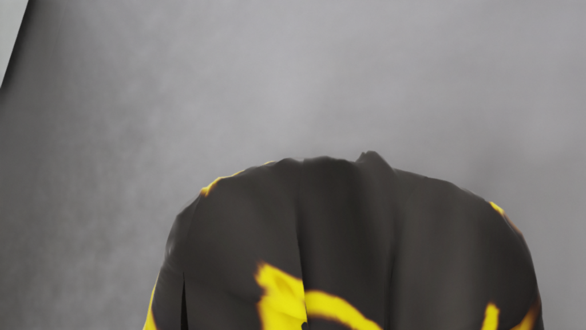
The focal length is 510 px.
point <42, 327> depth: 0.256 m
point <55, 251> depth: 0.259 m
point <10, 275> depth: 0.260 m
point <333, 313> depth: 0.145 m
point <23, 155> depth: 0.265 m
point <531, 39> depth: 0.251 m
